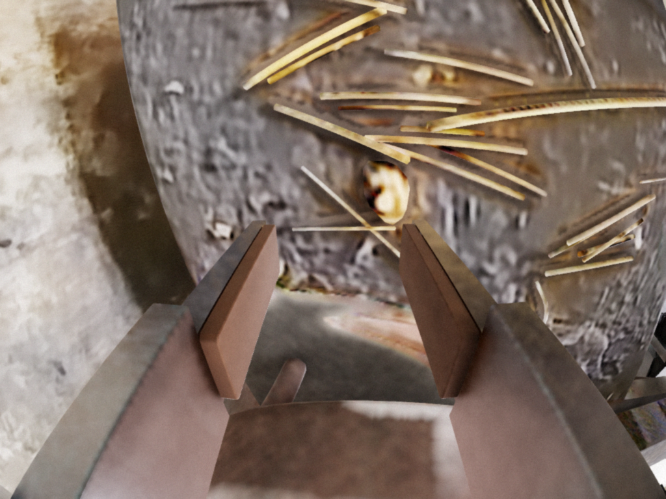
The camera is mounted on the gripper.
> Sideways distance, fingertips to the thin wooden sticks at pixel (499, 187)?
86 millimeters right
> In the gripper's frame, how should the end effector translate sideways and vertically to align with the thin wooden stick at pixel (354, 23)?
8 millimeters right, 87 millimeters up
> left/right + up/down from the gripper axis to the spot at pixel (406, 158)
33 millimeters right, 16 millimeters up
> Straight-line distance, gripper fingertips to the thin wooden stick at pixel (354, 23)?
Around 120 millimeters
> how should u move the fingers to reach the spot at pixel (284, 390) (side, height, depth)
35 millimeters left, 131 millimeters down, 53 millimeters forward
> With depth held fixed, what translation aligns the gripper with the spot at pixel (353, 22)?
7 millimeters right, 87 millimeters up
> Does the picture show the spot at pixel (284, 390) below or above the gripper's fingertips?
Below
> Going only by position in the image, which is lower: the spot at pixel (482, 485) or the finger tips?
The spot at pixel (482, 485)
